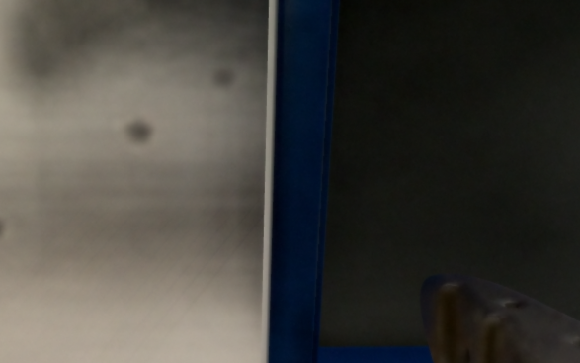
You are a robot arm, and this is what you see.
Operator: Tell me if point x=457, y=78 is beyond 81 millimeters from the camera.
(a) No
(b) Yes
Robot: (b)
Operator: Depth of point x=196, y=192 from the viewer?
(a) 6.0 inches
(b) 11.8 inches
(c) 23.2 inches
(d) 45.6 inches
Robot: (a)
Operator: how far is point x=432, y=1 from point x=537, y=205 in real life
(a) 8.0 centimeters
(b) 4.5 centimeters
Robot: (b)
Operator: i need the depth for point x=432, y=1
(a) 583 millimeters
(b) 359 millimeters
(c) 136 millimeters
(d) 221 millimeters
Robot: (c)
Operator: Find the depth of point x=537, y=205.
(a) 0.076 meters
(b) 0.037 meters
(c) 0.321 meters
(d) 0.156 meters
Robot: (d)
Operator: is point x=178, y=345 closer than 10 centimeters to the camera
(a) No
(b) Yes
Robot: (a)
